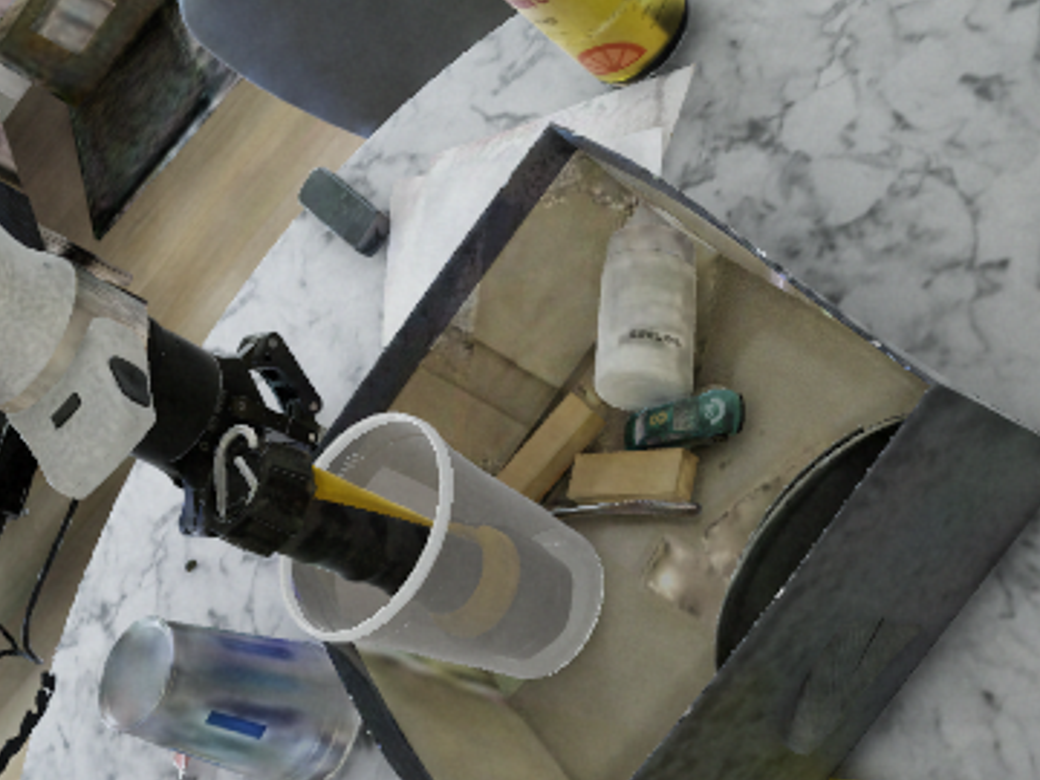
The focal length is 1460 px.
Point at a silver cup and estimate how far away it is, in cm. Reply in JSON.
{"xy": [206, 683], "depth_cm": 80.8}
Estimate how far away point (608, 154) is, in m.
0.735
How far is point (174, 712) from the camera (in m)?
0.799
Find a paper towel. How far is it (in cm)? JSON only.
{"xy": [602, 117], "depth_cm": 93.4}
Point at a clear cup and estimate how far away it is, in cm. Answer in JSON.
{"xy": [495, 608], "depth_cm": 71.8}
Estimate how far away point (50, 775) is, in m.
1.055
